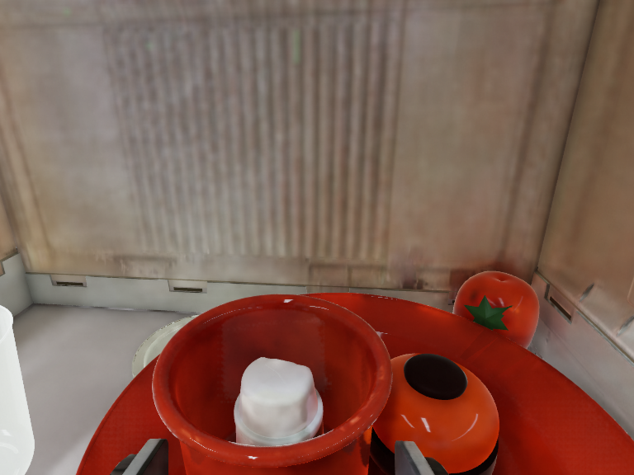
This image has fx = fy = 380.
- What is the distance between the camera and point (100,244)? (Unit: inches) Round it.
- 13 inches.
- Estimate depth: point (210,223). (Unit: inches) Round it.
- 12 inches.
- How far are point (466,52) and point (100,244) from each other? (Unit: inches) Round it.
- 13 inches.
